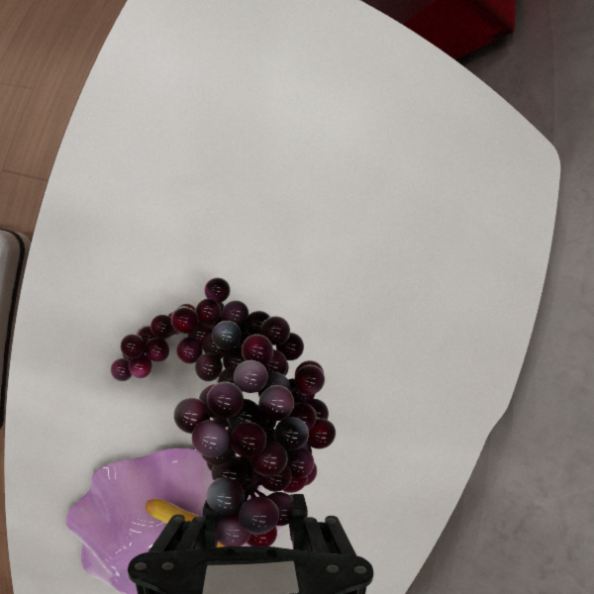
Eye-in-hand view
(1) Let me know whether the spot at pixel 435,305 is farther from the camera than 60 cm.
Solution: No
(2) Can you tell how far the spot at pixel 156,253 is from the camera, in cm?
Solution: About 29.0 cm
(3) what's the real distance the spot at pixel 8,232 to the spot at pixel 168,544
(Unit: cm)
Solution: About 80.4 cm
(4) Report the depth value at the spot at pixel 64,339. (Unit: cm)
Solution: About 26.9 cm
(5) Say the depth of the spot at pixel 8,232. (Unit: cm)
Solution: About 64.3 cm
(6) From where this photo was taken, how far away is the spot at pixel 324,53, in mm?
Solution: About 319 mm
